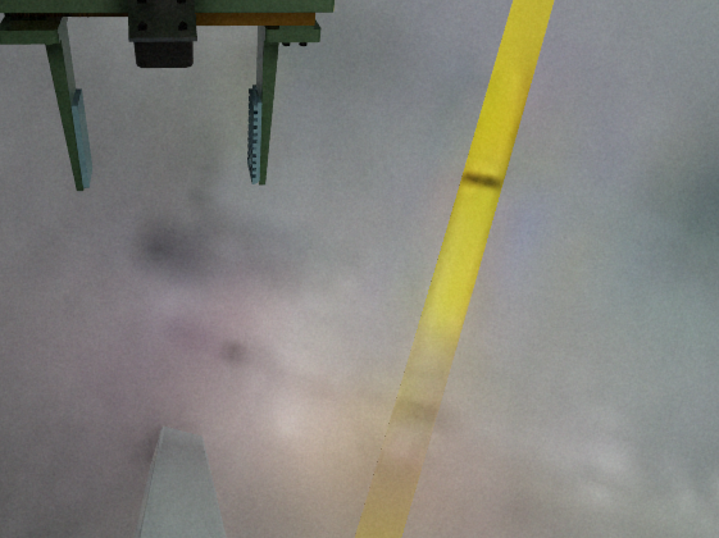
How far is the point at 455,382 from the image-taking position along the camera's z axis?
0.719 metres

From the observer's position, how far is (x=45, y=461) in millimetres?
600

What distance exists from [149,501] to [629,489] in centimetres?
58.6

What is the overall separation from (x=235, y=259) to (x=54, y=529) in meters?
0.313

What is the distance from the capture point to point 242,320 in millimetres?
665

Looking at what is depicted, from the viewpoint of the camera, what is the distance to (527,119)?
0.774 meters

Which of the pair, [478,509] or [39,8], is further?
[478,509]

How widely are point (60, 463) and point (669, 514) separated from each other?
640 millimetres

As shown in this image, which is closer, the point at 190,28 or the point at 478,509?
the point at 190,28

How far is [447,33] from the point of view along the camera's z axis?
0.759 meters

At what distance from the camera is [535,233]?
76.1 cm

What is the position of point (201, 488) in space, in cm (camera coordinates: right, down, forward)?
(-10.1, 13.9, 40.9)

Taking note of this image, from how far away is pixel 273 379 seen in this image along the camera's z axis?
0.668 meters

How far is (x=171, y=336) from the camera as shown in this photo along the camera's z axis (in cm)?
64.4

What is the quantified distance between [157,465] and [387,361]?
31.4 centimetres

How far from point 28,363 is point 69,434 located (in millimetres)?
80

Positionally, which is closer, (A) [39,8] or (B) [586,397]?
(A) [39,8]

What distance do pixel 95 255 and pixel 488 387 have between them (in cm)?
43.2

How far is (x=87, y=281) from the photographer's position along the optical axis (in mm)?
627

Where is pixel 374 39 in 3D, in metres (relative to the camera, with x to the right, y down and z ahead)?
(0.013, -0.252, 0.735)

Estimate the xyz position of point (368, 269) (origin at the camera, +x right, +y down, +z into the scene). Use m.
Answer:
(0.006, 0.001, 0.706)
